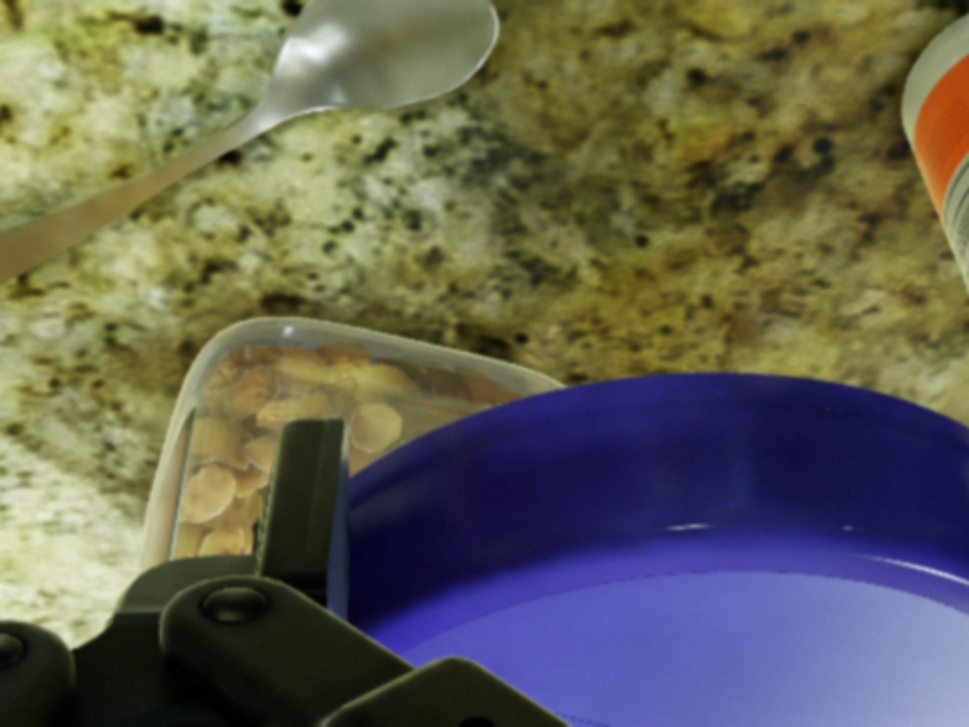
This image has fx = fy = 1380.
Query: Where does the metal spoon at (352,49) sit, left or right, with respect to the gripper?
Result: Left
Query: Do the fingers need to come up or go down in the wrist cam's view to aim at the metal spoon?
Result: Up
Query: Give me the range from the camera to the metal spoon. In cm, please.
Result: 31.1 centimeters
